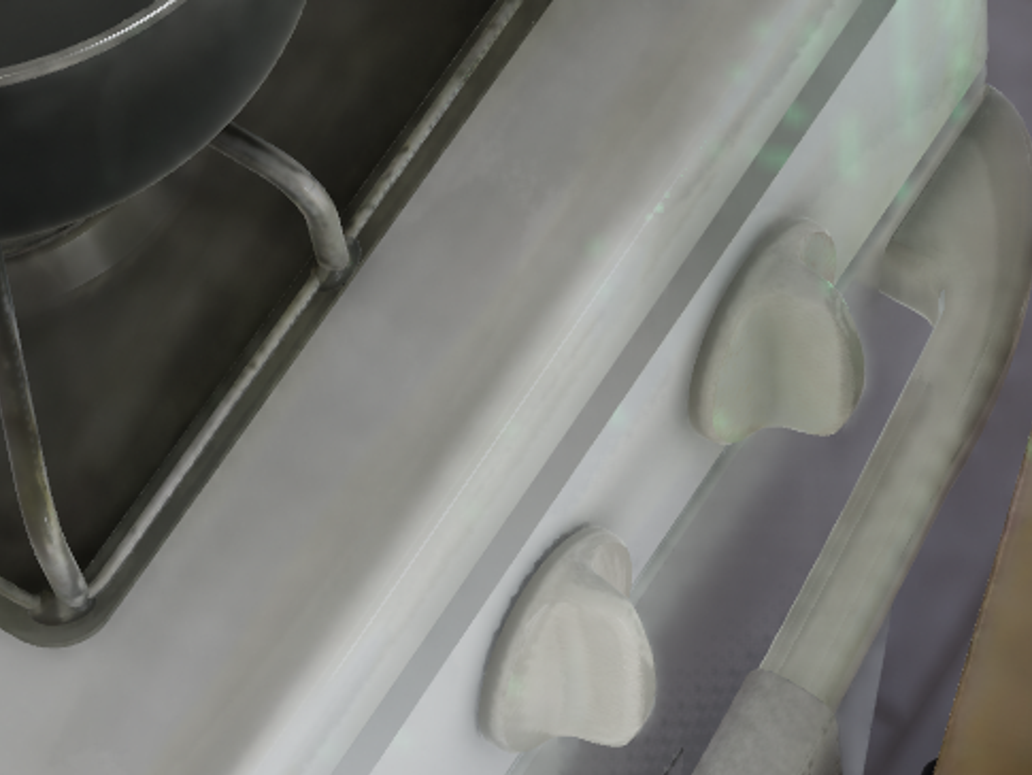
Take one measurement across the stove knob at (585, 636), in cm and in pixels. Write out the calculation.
True size ~ 3.3 cm
Opposite edges: (495, 643), (644, 633)
Apparent size = sqrt((644 - 495)**2 + (643 - 633)**2) = 149 px
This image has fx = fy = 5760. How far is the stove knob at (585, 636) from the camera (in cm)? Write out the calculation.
Distance = focal length * true size / apparent size = 5760 * 3.3 / 149 = 127.6 cm
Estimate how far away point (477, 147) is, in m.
1.281
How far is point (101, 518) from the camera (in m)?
1.269
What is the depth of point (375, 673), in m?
1.241
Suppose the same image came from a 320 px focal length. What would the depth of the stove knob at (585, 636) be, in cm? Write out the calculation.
Distance = focal length * true size / apparent size = 320 * 3.3 / 149 = 7.1 cm
